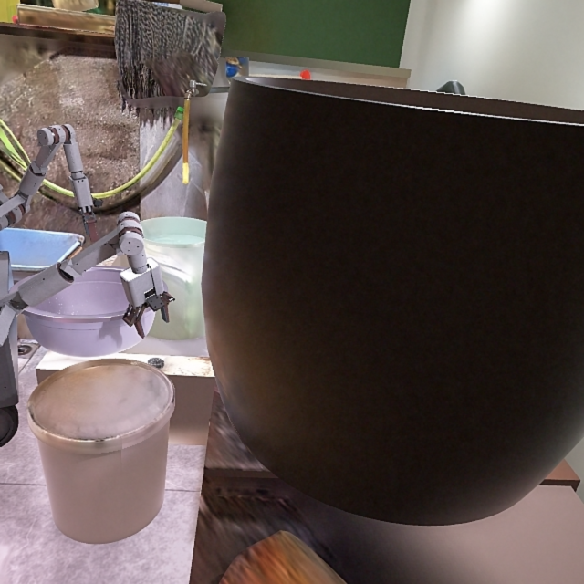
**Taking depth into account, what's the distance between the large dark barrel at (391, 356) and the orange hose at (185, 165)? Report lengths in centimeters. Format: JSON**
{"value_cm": 147.2}

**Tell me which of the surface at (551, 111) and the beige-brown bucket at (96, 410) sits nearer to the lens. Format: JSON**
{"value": "surface at (551, 111)"}

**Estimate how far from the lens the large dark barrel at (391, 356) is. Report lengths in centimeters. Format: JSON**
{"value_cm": 53.9}

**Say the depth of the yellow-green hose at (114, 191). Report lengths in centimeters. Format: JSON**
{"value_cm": 198.1}

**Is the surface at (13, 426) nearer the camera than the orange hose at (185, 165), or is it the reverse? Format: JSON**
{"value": "surface at (13, 426)"}

